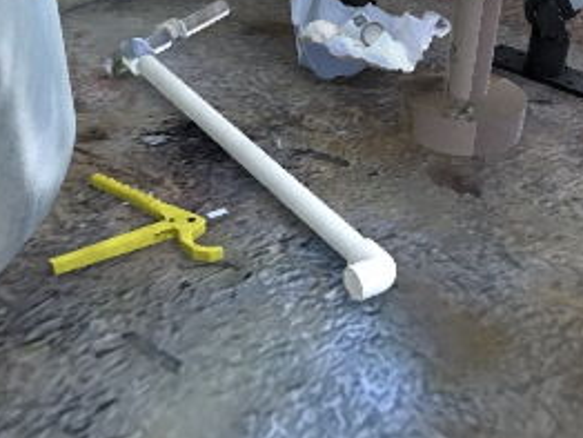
distance the surface at x=472, y=118 and the white plastic bag seen at x=412, y=32
Reply in plain English. I get 26.1 cm.
Range to the surface at x=477, y=43? Reply in plain English. 104.3 cm.
Compute the depth of the surface at x=388, y=270 in camera coordinates. Reply in plain English. 81.8 cm.
Depth reading at the white plastic bag seen at x=412, y=32? Reply in plain English. The depth is 125.4 cm.
